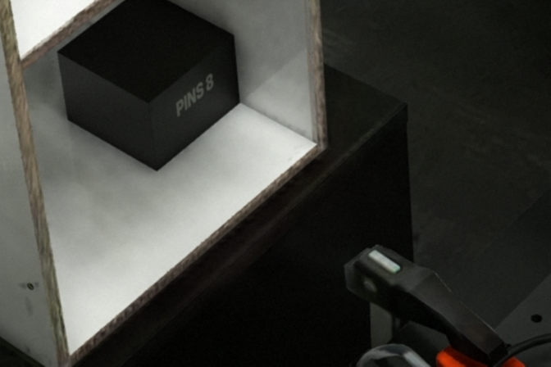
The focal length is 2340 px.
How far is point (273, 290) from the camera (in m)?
1.886
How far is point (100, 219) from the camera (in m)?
1.846
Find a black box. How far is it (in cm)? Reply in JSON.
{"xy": [99, 120], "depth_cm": 189.7}
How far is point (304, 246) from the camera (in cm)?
189.7
